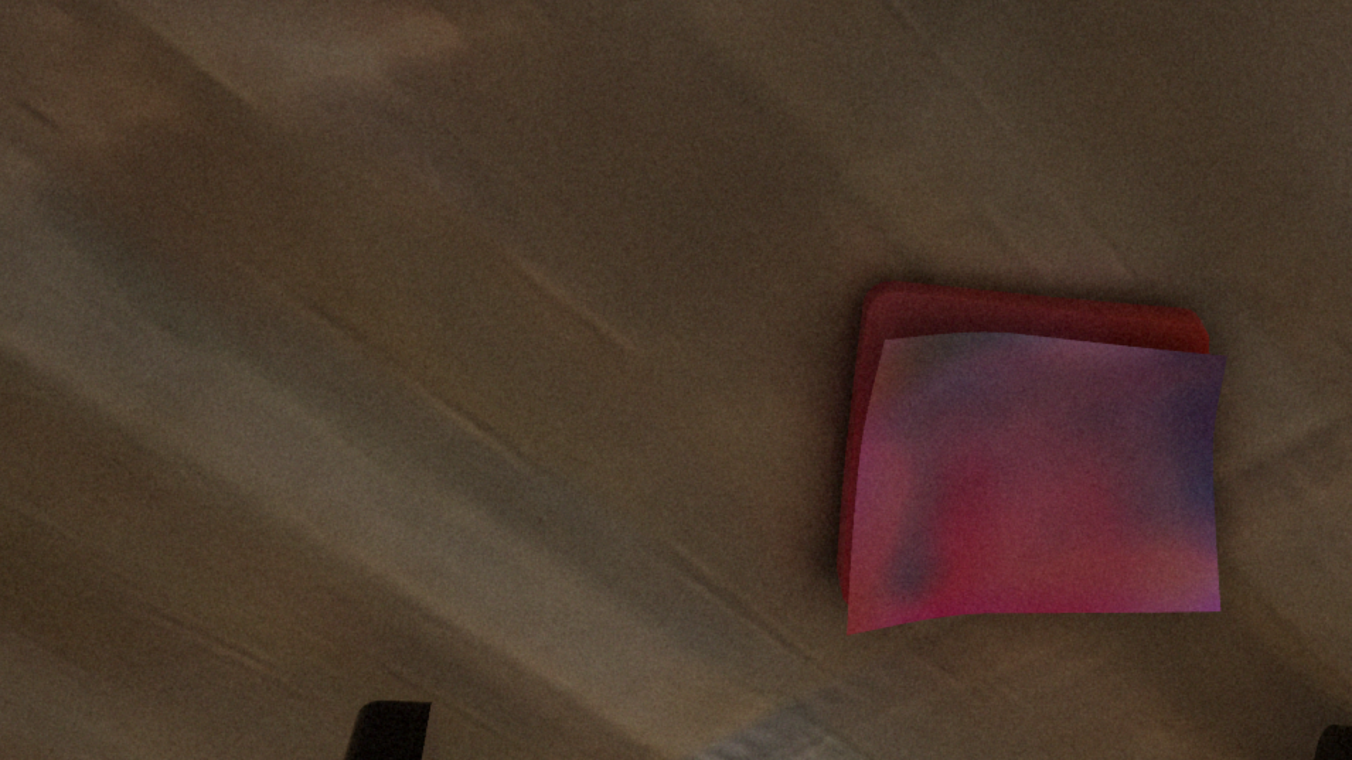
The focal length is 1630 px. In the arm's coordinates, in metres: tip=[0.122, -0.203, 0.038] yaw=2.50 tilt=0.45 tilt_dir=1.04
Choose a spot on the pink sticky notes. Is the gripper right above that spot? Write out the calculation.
Pink sticky notes: pixel (1004, 443)
Spot straight below the gripper: (745, 234)
Gap right in the picture: about 0.044 m
Gap up in the picture: about -0.035 m
Picture right, in the arm's axes = (cos(yaw), sin(yaw)) = (cos(2.50), sin(2.50)) = (-0.801, 0.598)
Picture up, in the arm's axes = (-sin(yaw), cos(yaw)) = (-0.598, -0.801)
Move = gap right * picture right + gap up * picture up = 0.044 * (-0.801, 0.598) + (-0.035) * (-0.598, -0.801) = (-0.014, 0.054) m
Target = tip + move = (0.122, -0.203) + (-0.014, 0.054) = (0.108, -0.149) m
Length of the move = sqrt((-0.014)^2 + 0.054^2) = 0.056 m
Lined up (within 0.02 m)? 0.056 >= 0.02, so no
